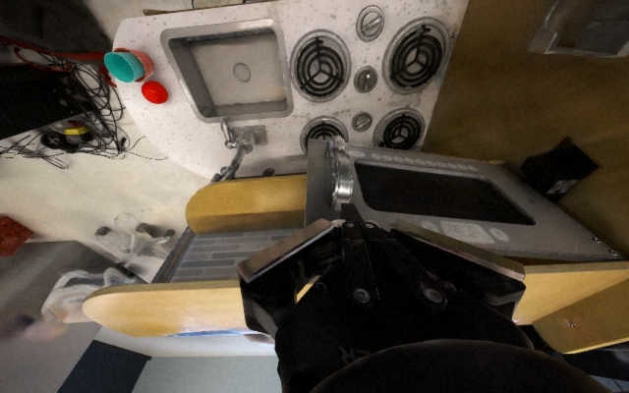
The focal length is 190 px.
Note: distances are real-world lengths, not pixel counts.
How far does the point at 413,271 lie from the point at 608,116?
11.83 inches

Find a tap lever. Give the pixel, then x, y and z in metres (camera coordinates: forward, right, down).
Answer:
[224, 127], at (0.475, -0.223, -0.171)

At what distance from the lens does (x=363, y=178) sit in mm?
242

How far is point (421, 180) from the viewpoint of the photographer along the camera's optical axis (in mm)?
257

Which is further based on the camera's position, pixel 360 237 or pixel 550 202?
pixel 550 202

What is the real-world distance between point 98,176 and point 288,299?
6.282 ft

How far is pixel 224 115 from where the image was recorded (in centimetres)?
49.4

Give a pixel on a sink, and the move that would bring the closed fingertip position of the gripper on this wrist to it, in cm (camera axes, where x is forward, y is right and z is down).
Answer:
(237, 67), offset (31.2, -22.1, -33.6)

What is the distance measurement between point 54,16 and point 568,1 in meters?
1.271

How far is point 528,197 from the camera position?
0.798 feet

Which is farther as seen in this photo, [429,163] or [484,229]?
[429,163]

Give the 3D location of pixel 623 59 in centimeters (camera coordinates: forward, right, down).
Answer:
(18.0, 29.1, -12.9)

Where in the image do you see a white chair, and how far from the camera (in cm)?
[113, 277], 135.7 cm

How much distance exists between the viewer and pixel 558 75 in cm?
23.0

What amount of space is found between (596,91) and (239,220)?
0.510 metres

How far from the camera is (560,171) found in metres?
0.226

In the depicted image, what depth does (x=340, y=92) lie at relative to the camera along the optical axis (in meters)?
0.448

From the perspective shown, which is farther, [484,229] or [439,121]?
[439,121]

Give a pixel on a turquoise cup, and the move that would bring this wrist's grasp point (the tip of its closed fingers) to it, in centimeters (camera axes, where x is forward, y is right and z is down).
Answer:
[120,70], offset (21.8, -41.8, -26.7)

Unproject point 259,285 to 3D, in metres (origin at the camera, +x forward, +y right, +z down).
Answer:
(0.079, -0.023, 0.037)

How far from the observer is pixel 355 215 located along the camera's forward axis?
5.48 inches

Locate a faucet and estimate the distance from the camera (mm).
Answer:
[216,177], 456 mm
